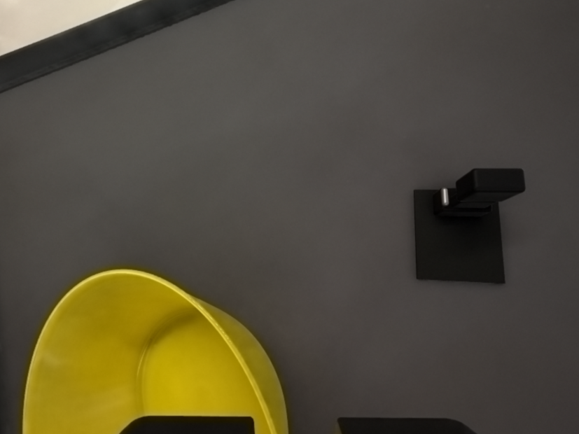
Tell me the distance from the viewpoint to the spot at pixel (472, 115). (in centimetres) No need to be exact.
Answer:
25cm
Tell me the distance from the viewpoint to the spot at pixel (313, 418). (in centimetres) No need to be exact.
Answer:
20cm
Tell me the distance from the viewpoint to the spot at pixel (238, 289). (in centimetres) No need to be exact.
Answer:
23cm
Tell me the distance from the viewpoint to the spot at pixel (283, 166). (in centimetres) No need to be exact.
Answer:
25cm
